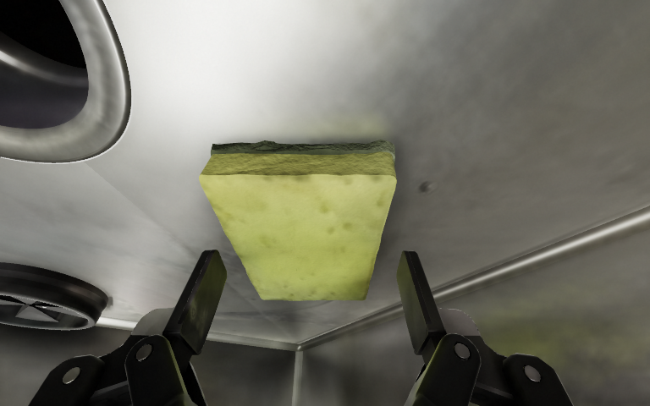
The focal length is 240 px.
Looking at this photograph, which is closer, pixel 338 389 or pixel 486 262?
pixel 486 262

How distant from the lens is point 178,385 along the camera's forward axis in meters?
0.070

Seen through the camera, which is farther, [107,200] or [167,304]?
[167,304]

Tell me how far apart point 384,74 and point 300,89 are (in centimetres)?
2.7

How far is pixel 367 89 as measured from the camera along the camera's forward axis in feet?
0.257

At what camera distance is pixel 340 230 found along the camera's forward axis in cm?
10.5

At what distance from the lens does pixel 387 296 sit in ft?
0.660

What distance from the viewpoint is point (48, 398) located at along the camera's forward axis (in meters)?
0.067

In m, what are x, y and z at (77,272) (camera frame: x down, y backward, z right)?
(0.050, -0.172, -0.176)

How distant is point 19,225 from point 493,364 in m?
0.233

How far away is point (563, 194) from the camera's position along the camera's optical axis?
11.1cm

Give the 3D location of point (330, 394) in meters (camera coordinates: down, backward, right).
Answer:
(0.199, -0.251, 0.006)

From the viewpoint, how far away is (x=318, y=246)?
11.4 centimetres

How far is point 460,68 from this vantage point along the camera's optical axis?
0.240 feet

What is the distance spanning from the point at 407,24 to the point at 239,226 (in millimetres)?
91

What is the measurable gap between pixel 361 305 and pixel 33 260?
23.8cm

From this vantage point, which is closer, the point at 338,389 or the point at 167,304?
the point at 167,304
